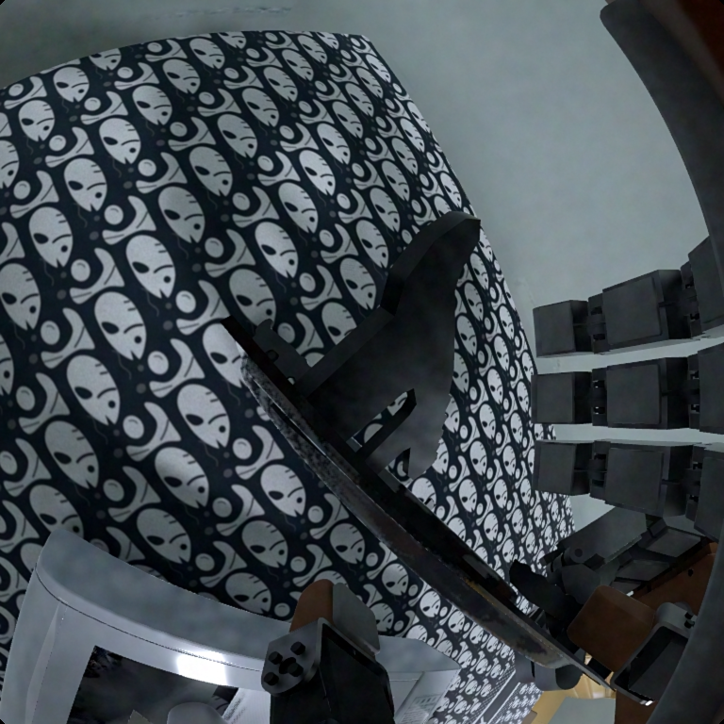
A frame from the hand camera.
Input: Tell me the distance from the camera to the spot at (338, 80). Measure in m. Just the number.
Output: 0.283
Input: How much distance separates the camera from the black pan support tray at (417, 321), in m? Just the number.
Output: 0.037
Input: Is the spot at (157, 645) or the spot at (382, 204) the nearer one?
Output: spot at (157, 645)
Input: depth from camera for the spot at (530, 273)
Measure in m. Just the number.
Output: 0.438
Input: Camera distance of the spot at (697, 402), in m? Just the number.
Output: 0.097
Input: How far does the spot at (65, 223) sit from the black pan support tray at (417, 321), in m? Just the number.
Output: 0.238
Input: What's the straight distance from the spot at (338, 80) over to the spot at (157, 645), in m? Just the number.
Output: 0.464
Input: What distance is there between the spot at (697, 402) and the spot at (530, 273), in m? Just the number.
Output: 0.381
